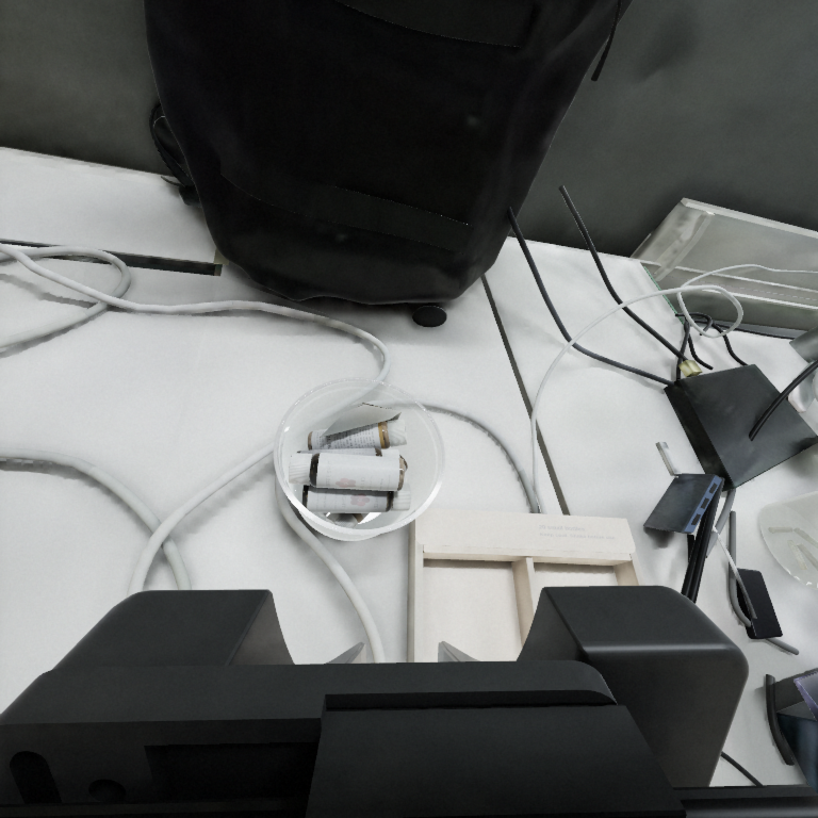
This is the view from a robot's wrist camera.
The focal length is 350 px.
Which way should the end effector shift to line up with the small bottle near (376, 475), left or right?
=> left
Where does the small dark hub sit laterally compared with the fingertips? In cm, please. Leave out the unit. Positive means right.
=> +27.7
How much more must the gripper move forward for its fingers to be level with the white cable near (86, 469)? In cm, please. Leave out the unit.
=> 11.6
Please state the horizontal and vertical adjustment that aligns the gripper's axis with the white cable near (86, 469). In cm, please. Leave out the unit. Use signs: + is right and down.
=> -21.4, -2.7
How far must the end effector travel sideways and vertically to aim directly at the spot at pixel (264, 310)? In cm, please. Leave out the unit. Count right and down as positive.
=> -14.0, -13.2
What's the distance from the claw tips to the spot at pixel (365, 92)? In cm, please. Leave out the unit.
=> 37.2
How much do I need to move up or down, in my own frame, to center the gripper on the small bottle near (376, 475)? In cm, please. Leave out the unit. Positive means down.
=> -2.2
